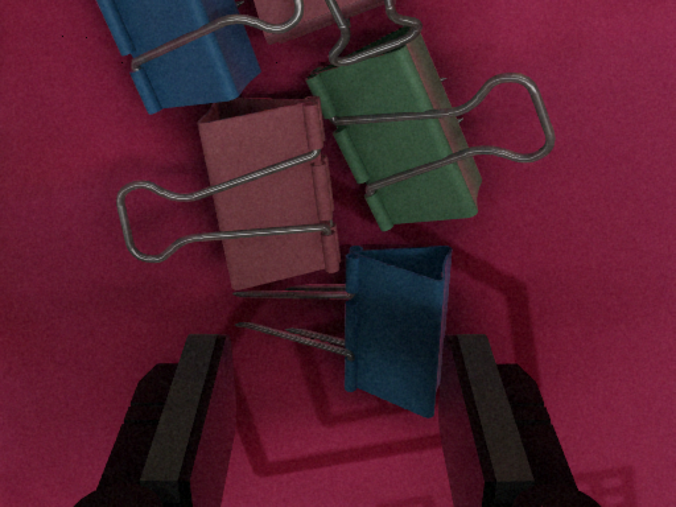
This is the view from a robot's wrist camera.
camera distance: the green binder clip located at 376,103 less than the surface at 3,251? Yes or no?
yes

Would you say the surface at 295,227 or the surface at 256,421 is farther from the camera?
the surface at 256,421

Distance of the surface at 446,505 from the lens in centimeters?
18.6 centimetres

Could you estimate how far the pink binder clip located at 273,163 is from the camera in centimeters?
13.1 centimetres

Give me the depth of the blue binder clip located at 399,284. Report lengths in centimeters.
14.5 centimetres

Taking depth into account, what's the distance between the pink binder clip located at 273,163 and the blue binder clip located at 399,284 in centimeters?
3.4 centimetres

